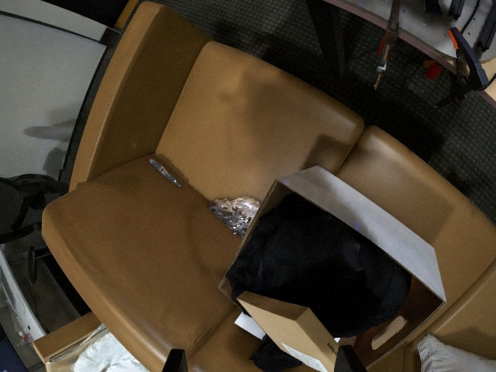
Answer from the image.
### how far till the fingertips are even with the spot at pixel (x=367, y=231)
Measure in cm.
28.8

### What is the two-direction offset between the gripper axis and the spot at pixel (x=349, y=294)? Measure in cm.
16.9 to the right, 10.9 down

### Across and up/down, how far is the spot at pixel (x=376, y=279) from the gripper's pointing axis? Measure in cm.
19.8 to the right, 6.7 down

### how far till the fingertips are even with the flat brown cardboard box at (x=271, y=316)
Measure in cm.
22.1

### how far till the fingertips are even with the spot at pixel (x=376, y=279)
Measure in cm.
23.4

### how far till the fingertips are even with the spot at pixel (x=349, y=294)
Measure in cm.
27.3

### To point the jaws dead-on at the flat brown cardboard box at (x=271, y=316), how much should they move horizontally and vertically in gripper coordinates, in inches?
1.1 to the right, 4.3 down

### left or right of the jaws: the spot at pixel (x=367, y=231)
right

